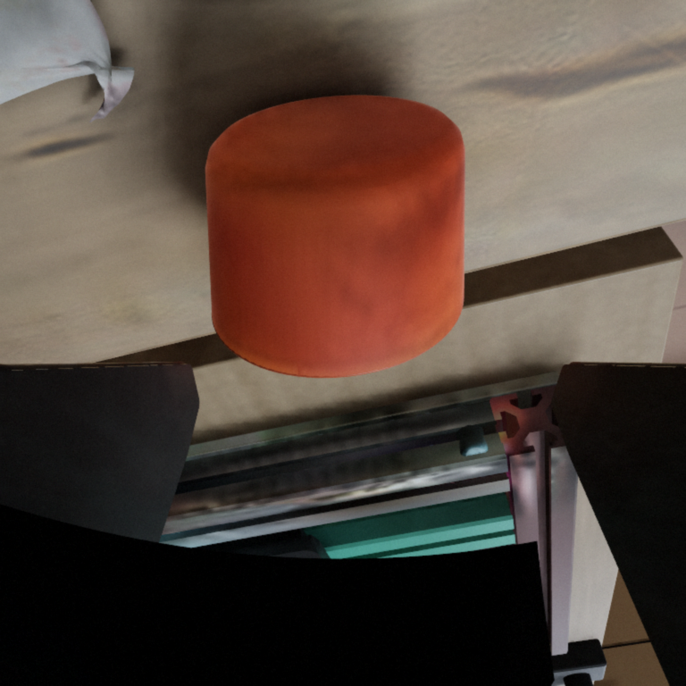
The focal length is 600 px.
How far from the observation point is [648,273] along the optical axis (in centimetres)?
29.9

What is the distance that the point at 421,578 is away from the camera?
0.058 ft

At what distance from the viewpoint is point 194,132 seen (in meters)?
0.177

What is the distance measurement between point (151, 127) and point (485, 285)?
0.635 feet

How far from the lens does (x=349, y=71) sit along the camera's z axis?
0.167m

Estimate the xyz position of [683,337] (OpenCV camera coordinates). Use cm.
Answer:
(91.8, -1.6, 161.9)

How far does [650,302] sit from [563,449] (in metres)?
0.089

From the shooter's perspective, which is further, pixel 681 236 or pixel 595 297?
pixel 681 236

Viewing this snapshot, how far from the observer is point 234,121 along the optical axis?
0.175m

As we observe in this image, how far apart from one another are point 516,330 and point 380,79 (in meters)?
0.187

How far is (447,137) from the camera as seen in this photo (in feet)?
0.449

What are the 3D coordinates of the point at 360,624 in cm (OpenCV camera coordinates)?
(0.1, 0.9, 2.0)

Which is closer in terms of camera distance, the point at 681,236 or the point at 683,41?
the point at 683,41

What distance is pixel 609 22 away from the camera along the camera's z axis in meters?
0.162

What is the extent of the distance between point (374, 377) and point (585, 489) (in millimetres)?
235

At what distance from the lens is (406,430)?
0.349 metres

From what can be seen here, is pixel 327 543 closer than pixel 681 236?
Yes
